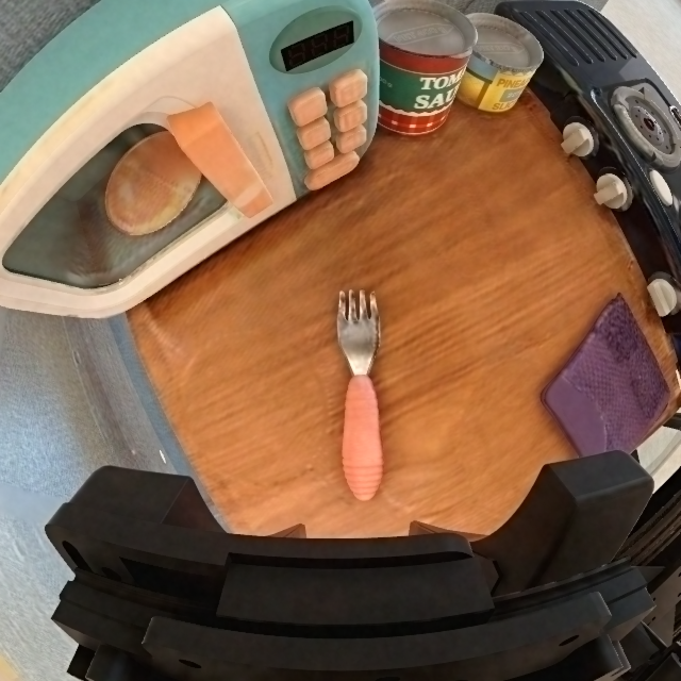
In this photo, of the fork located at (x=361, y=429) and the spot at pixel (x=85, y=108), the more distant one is the fork located at (x=361, y=429).
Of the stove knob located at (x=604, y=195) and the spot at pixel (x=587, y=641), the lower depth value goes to the spot at pixel (x=587, y=641).
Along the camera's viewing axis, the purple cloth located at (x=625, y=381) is 8 inches out.
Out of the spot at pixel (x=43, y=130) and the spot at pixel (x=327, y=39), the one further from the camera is the spot at pixel (x=327, y=39).
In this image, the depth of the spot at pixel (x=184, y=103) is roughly 4 inches.
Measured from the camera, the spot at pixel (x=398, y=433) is 9 inches away.
